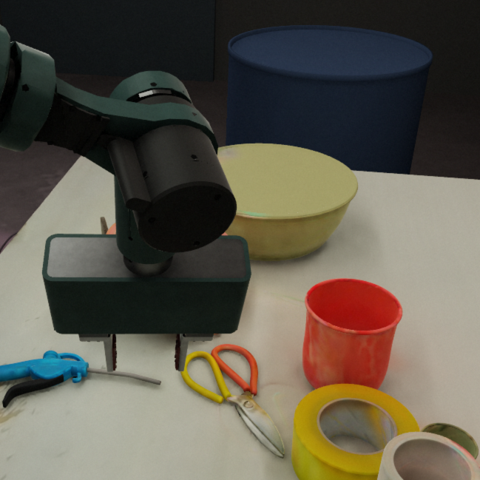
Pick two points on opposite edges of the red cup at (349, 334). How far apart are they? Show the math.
Real span ≈ 10.7 cm
Opposite edges: (304, 332), (394, 336)
Span in pixels = sqrt((394 - 304)^2 + (336 - 332)^2) = 90 px
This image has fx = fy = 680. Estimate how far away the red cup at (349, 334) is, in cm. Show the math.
Depth = focal length * real span / span in pixels = 680 * 10.7 / 90 = 80.8 cm
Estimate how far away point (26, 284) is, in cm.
107.2
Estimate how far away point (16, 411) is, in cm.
83.0
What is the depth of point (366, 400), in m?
0.770
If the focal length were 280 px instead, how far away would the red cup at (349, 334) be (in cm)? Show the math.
Depth = focal length * real span / span in pixels = 280 * 10.7 / 90 = 33.3 cm
